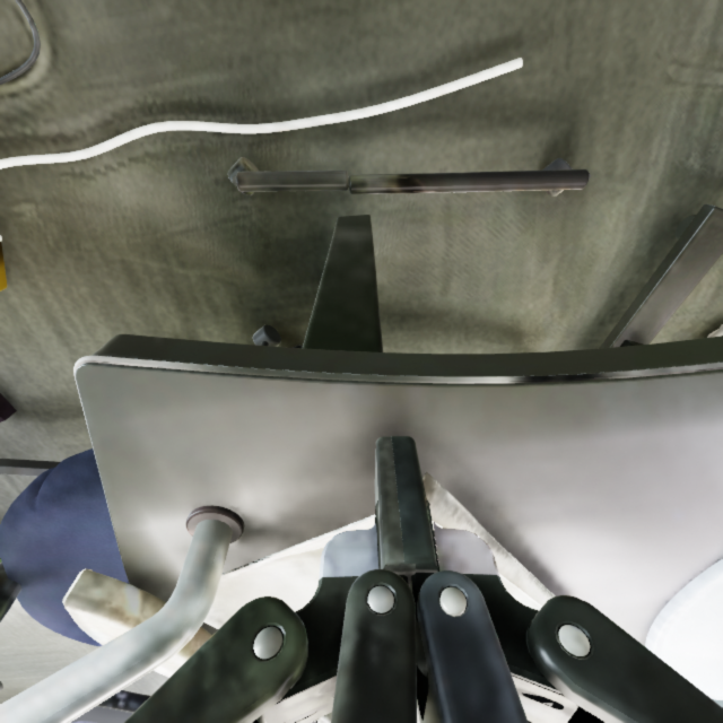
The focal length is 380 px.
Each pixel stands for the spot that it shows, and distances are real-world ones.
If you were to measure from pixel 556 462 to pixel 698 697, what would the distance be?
2.56 inches

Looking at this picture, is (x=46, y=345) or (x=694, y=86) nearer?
(x=694, y=86)

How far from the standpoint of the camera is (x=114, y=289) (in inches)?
31.76

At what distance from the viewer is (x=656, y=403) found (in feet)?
0.35

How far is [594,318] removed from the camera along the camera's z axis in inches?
33.64

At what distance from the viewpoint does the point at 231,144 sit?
671mm

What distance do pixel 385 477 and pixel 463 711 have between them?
4.4 cm

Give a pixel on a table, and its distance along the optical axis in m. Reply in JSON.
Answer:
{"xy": [150, 653], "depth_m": 0.101}

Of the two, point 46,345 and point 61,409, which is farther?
point 61,409

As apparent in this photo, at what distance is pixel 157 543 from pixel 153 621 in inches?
1.36

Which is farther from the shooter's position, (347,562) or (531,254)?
(531,254)

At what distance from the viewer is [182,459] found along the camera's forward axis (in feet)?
0.37

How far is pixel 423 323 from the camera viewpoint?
0.86 m

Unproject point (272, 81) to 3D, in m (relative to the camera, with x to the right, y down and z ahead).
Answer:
(-0.144, -0.455, 0.626)

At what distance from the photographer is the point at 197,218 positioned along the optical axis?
73.5 centimetres

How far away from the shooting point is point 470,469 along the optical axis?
0.386 feet

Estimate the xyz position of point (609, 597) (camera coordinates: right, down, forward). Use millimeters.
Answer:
(102, 97, 158)

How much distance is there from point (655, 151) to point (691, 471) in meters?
0.81
